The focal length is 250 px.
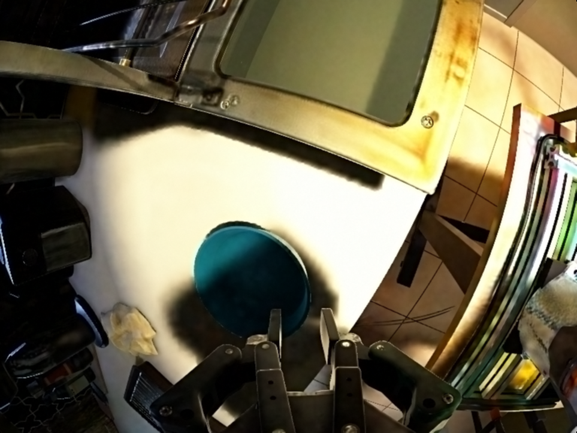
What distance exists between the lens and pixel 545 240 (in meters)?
0.230

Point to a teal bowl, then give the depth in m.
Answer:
(248,280), 0.251 m

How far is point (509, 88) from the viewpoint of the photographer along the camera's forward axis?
751mm

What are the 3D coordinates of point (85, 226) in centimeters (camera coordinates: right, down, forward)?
(-35.2, 1.8, 32.9)

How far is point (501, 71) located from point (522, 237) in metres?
1.106

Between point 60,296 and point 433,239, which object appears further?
point 433,239

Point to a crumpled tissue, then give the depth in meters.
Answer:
(125, 331), 0.335 meters

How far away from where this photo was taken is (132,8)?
7.6 cm

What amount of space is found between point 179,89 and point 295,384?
0.345m

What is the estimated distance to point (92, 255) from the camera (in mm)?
363

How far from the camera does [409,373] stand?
9.1 cm

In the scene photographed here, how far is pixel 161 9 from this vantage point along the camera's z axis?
0.157 m

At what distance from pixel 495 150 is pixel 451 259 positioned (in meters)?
0.790

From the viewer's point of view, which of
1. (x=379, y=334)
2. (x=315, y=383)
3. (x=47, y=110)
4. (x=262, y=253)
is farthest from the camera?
(x=315, y=383)

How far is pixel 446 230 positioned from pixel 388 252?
52.2 centimetres

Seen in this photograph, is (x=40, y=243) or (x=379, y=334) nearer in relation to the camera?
(x=40, y=243)

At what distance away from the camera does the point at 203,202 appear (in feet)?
0.841

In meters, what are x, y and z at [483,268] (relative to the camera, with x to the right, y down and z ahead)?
(0.321, 0.086, 0.314)

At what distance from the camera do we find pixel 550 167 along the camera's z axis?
229mm
